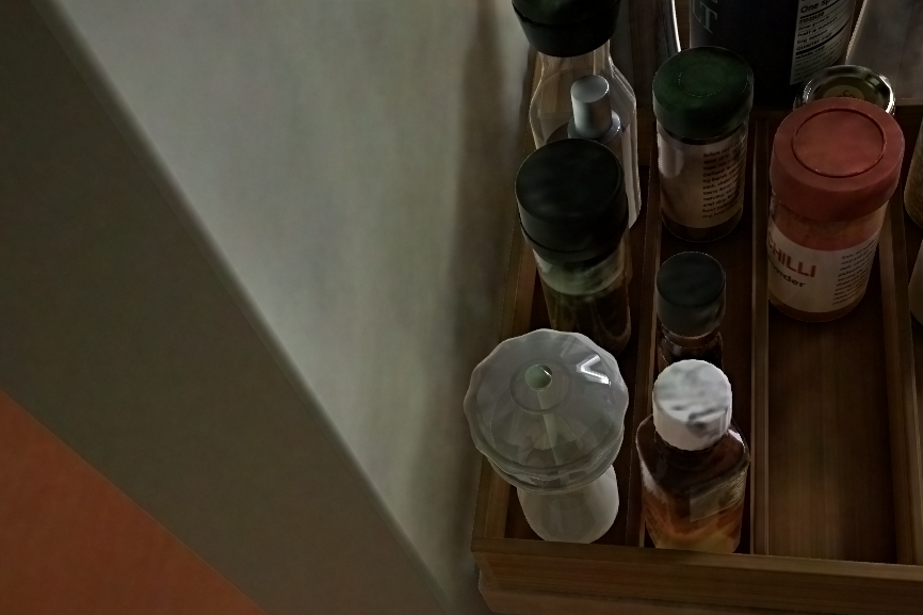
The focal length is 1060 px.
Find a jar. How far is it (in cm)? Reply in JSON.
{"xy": [829, 230], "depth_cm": 48.3}
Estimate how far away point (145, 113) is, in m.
0.218
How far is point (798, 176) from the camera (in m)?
0.466
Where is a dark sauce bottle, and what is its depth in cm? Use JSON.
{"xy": [698, 303], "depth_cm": 40.4}
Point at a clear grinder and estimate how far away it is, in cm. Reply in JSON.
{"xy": [522, 393], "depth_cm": 42.6}
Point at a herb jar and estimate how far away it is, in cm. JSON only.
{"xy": [701, 184], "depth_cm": 54.7}
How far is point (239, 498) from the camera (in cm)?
40.2
